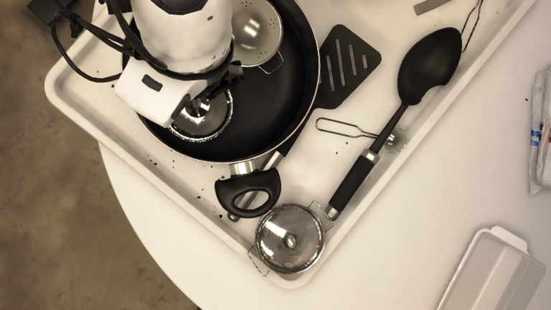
At what distance from the camera does the plastic container located at (519,245) appear (centimetres)? Digits only.

88.0

I need to know: is pixel (42,39) over 92 cm from the camera? (Y/N)

Y

Depth to pixel (64,104), please. Answer in centimetres. Digits only.

77.6

Using depth, how far is the small steel pot located at (316,219) from the black handled utensil located at (420,65) (centimetres)? Digits only.

27.2

Work out how far the black handled utensil located at (420,65) is from the camera's viewpoint. Answer in centimetres. Digits only.

86.2

Can you tell how far the small steel pot located at (316,219) is from the camera (centimetres)? Digits only.

81.9

